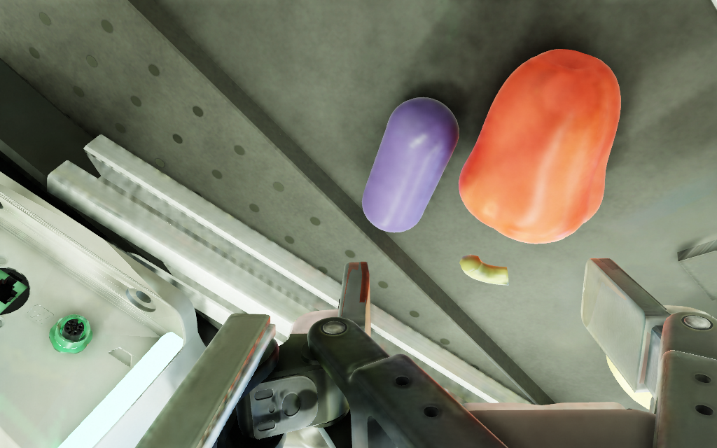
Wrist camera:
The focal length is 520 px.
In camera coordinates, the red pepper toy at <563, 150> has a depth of 17 cm.
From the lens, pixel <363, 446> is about 10 cm away.
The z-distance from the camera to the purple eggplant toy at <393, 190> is 22 cm.
